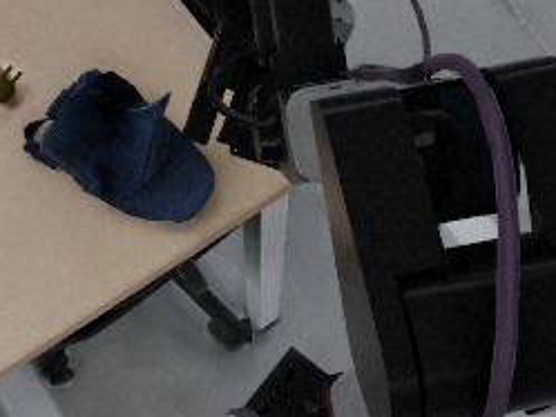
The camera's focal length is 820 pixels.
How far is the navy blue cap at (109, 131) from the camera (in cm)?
95.4
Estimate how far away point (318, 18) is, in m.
0.543
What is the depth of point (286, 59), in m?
0.546
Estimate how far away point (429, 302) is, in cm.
27.0
